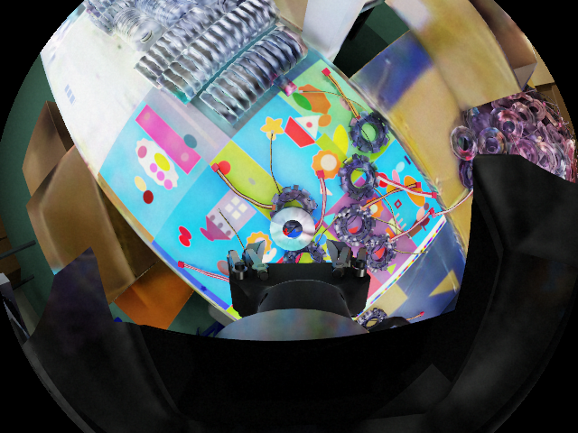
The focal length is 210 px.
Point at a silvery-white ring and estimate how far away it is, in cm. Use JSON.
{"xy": [286, 211], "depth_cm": 26.3}
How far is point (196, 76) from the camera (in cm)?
19.7
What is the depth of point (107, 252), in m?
0.399
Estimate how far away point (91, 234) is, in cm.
37.1
